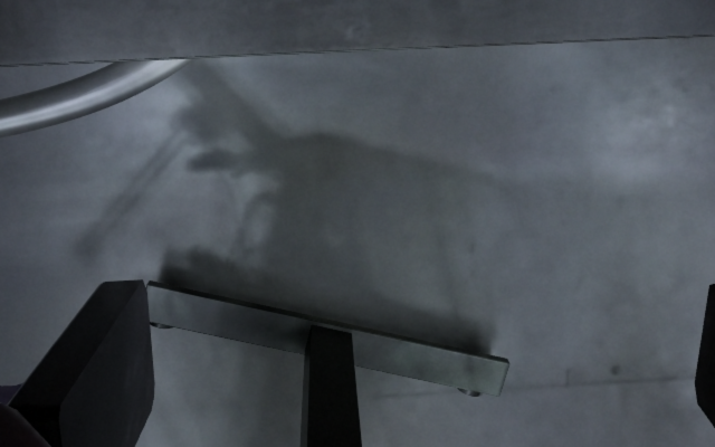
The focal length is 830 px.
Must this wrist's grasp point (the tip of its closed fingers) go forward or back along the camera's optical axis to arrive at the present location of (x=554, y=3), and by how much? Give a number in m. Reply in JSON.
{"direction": "forward", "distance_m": 0.268}

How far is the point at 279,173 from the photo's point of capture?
4.282 feet

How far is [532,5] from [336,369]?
0.820 metres

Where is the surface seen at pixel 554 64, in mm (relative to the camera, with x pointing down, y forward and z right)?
(-245, 1276, 303)

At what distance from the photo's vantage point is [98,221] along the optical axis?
131.5 centimetres

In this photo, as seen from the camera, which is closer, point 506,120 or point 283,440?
point 506,120

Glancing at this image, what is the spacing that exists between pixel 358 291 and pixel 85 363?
4.151 feet

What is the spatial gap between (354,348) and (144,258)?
366 millimetres

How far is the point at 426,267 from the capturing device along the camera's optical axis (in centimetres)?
135.4

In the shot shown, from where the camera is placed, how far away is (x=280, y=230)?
132.9 centimetres

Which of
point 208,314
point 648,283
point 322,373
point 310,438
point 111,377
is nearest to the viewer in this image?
point 111,377

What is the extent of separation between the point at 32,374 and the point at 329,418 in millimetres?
946

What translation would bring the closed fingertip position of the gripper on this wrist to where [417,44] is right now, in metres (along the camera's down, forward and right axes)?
(-0.103, 0.271, 0.019)

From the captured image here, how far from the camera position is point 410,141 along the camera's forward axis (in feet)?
4.262

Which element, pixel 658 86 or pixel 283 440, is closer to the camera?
pixel 658 86

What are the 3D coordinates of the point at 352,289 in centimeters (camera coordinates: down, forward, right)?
(10.9, 136.0, -0.8)

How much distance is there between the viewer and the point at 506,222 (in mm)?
1339

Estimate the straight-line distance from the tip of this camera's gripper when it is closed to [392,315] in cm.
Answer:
124.1

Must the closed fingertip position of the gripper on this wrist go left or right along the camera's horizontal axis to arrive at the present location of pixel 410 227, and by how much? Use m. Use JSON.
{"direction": "right", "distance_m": 0.075}

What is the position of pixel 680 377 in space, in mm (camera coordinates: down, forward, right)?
(263, 1421, 554)

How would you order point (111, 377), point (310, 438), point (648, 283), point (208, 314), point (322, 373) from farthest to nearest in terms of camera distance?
point (648, 283), point (208, 314), point (322, 373), point (310, 438), point (111, 377)

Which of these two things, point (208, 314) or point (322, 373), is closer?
point (322, 373)

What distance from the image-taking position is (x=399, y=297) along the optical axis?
1366 millimetres

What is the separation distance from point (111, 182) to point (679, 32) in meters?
1.040

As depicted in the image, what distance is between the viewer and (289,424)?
1418 millimetres

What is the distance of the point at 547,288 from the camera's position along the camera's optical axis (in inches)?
53.97

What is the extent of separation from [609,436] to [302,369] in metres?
0.549
